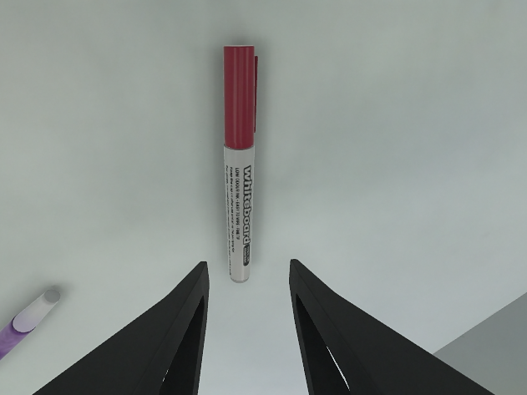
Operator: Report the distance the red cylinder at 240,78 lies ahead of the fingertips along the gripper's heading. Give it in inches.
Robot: 1.3 inches
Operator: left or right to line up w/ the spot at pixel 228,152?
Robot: Left
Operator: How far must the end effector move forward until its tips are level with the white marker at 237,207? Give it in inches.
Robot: 1.5 inches
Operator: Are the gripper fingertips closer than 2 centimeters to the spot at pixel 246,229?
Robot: Nope
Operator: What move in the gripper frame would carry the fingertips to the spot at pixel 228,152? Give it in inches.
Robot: Left 0.4 inches; up 1.7 inches; forward 1.5 inches
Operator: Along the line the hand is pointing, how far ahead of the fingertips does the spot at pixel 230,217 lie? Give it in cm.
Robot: 4.2 centimeters
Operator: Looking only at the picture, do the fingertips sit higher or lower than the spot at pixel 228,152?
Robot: Lower
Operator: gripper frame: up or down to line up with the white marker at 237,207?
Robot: Up
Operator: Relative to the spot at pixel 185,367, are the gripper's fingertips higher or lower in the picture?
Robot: Higher
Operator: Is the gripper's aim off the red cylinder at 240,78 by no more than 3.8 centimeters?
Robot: Nope
